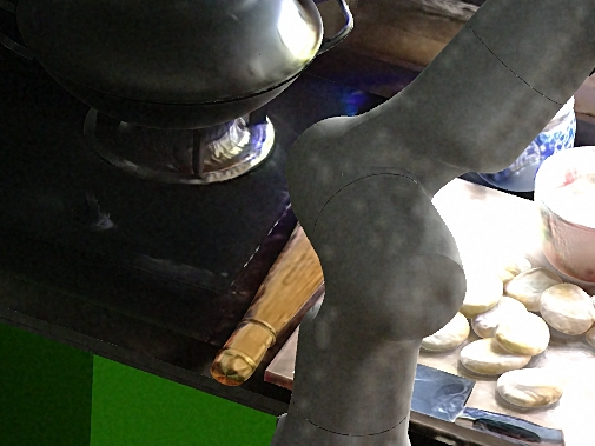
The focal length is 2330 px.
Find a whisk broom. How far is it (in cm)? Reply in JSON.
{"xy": [249, 335], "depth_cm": 243.2}
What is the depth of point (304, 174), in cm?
204.1
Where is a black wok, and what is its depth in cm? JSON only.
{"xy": [197, 117], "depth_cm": 260.0}
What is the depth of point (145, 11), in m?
2.599
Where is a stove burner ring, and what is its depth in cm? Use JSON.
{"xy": [263, 141], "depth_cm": 276.9}
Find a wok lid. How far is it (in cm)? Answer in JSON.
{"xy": [179, 47], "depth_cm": 258.3}
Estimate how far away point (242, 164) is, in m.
2.721
